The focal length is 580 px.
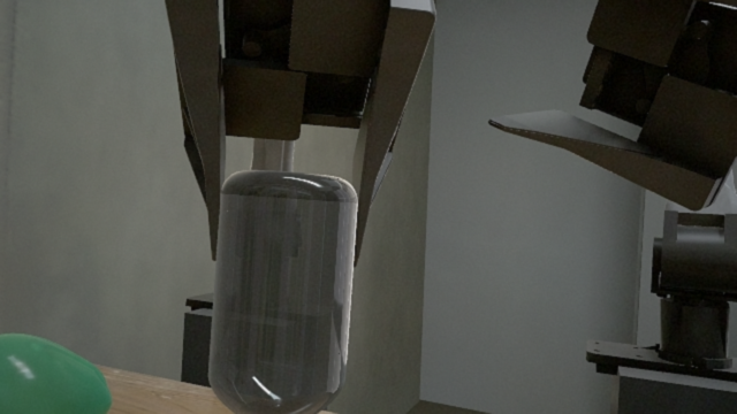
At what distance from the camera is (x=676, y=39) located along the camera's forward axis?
310mm

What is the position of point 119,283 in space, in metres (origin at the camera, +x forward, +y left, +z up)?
(1.167, 0.501, -0.154)

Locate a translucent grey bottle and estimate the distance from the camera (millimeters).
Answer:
(271,363), 239 millimeters

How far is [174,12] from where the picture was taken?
23.6 cm

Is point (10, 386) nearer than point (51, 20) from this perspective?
Yes

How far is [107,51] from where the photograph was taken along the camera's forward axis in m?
1.122

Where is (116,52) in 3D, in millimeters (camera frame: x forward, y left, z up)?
(1143, 495, 305)

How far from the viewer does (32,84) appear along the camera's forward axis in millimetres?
981

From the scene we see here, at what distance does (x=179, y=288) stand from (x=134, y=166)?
1.004ft

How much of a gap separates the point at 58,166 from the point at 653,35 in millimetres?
1004

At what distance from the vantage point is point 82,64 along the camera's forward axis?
3.512 feet

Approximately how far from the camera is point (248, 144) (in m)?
1.561

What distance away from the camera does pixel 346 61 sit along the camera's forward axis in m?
0.279

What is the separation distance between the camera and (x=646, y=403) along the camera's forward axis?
0.539 meters

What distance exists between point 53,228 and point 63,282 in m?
0.102

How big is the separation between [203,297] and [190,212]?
2.010ft

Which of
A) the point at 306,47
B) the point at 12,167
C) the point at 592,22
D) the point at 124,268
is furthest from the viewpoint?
the point at 124,268

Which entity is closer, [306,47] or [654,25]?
[306,47]
